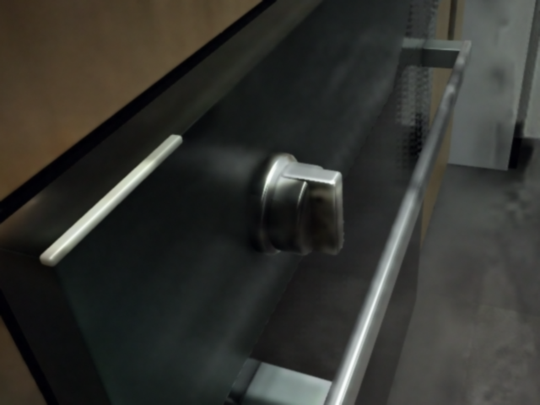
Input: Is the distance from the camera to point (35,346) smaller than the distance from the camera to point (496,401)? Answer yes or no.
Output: yes
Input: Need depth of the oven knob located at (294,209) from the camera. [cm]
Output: 21.9 cm
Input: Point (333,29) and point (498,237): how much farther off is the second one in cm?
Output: 93.1 cm
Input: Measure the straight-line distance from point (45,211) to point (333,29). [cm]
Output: 19.3 cm
